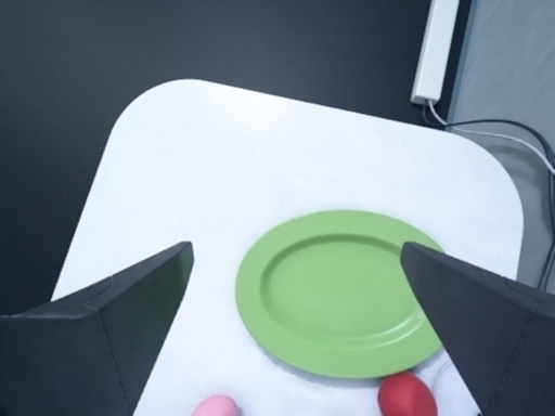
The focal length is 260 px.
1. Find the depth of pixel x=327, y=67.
68.6 cm from the camera.
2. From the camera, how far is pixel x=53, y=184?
About 68.7 cm.
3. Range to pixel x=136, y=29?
Pixel x=136, y=29 sits about 73.8 cm away.
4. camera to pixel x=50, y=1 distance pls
77.0 cm from the camera.
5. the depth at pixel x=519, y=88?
About 43.1 cm.
